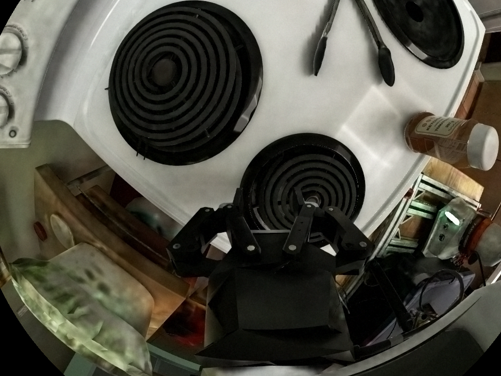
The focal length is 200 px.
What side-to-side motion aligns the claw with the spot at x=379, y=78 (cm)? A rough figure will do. right: 17 centimetres
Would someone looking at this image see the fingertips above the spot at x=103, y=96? no
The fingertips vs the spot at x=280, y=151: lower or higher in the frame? lower
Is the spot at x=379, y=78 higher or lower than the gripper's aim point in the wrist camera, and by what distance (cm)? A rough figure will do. up: 14 centimetres
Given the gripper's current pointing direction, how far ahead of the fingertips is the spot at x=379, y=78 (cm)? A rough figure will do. 8 centimetres
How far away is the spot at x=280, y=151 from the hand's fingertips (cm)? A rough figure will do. 7 centimetres
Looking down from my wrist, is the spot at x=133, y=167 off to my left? yes
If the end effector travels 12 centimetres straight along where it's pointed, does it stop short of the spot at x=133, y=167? no
